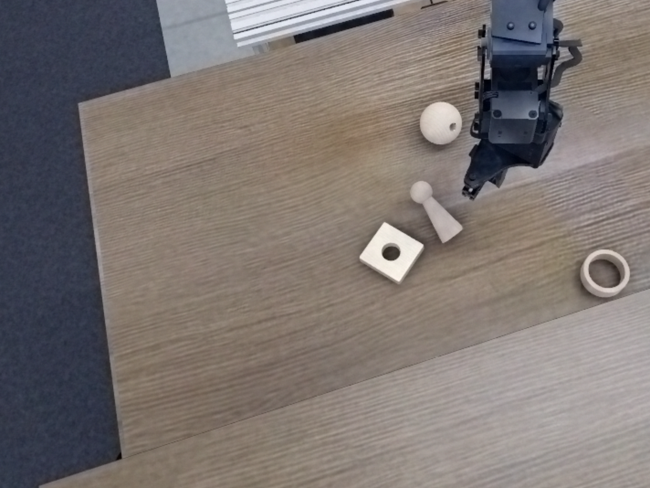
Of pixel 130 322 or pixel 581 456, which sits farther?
pixel 130 322

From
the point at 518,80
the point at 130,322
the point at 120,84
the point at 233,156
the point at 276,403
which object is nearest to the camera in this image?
the point at 518,80

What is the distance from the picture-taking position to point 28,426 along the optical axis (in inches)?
54.17

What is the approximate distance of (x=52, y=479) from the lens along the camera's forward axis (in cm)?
133.4

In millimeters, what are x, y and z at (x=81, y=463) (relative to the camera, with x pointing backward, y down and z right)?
(-1335, 409, -449)

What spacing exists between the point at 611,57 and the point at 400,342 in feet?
1.209

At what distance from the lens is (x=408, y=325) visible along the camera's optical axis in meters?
0.603

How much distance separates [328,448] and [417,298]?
0.200 meters

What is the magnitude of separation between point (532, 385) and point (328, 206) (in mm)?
284

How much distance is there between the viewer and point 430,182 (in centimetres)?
64.7

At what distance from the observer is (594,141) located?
0.635 metres

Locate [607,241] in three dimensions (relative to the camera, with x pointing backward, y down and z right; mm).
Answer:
(-600, -2, 262)

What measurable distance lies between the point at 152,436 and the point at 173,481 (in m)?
0.157

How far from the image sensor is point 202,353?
0.624 meters

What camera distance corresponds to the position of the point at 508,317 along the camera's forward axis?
23.28 inches

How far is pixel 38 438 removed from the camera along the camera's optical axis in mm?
1365

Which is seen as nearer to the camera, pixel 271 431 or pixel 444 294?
pixel 271 431

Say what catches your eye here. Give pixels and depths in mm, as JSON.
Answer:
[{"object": "wooden ball", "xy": [443, 123], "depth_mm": 624}, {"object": "square tile", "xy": [388, 239], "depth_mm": 623}, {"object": "wooden ring", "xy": [600, 292], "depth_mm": 574}]
